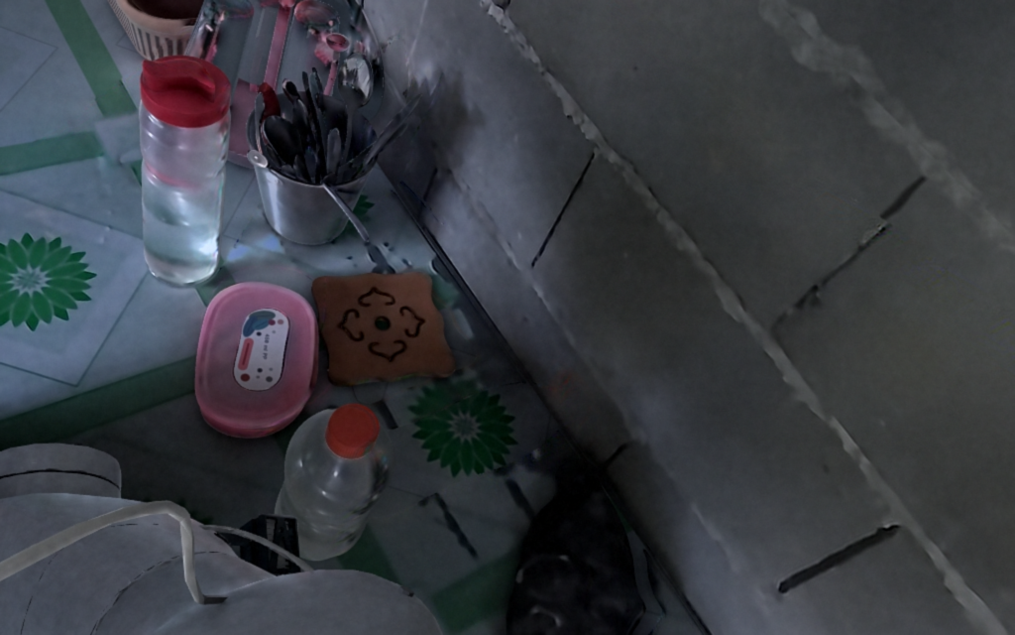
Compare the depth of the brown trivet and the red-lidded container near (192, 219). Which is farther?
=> the brown trivet
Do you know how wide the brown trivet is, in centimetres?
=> ~14.5 centimetres
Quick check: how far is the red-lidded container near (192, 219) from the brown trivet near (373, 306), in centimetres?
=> ~22.6 centimetres
